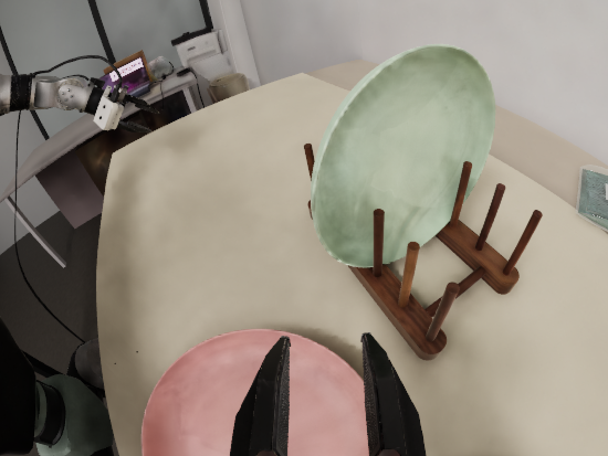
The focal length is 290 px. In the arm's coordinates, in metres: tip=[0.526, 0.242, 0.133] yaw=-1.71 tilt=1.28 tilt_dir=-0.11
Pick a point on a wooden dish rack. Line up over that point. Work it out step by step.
Wooden dish rack: at (484, 258)
Going straight down, the gripper lands at: (343, 387)
Offset right in the picture ~ 0.140 m
Offset up in the picture ~ 0.100 m
Picture right, in the arm's axes = (cos(yaw), sin(yaw)) = (cos(-1.71), sin(-1.71)) = (-0.139, -0.990)
Picture up, in the arm's axes = (-sin(yaw), cos(yaw)) = (0.990, -0.139)
Move = offset right * picture right + offset up * picture up = 0.140 * (-0.139, -0.990) + 0.100 * (0.990, -0.139) = (0.080, -0.152) m
Goal = tip + move = (0.526, 0.242) + (0.080, -0.152) = (0.606, 0.090) m
Distance to move = sqrt(0.080**2 + (-0.152)**2) = 0.172 m
Lined up to begin with (within 0.02 m)? 0.172 >= 0.02, so no
